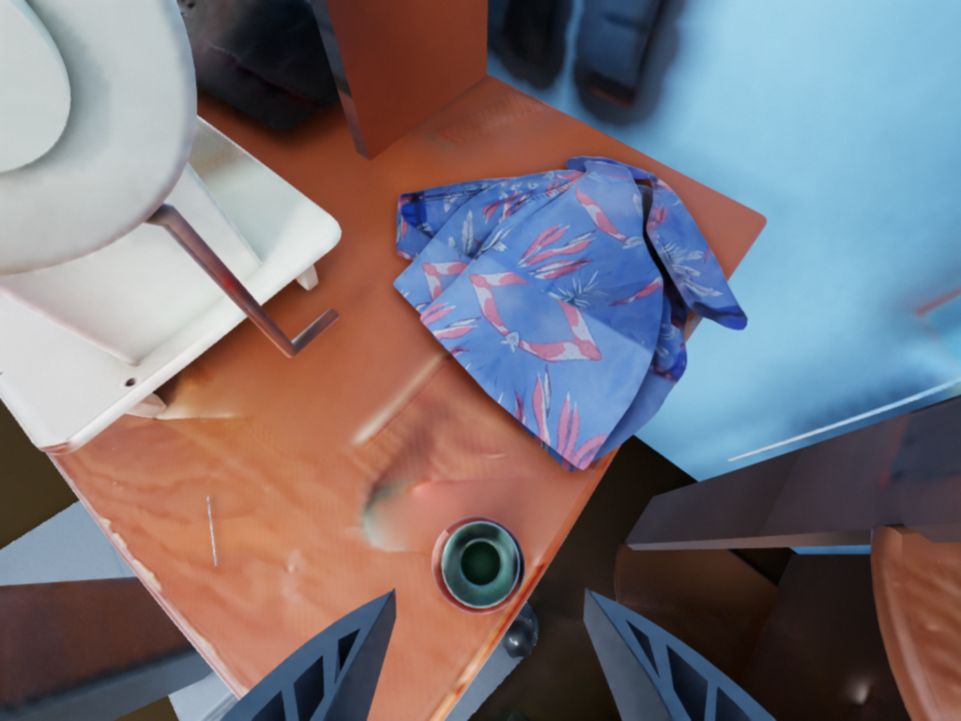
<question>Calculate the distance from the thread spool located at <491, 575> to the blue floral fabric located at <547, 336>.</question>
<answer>approximately 16.7 centimetres</answer>
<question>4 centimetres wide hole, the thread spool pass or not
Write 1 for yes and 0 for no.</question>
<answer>1</answer>
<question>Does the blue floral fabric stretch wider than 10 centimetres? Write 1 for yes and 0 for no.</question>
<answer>1</answer>
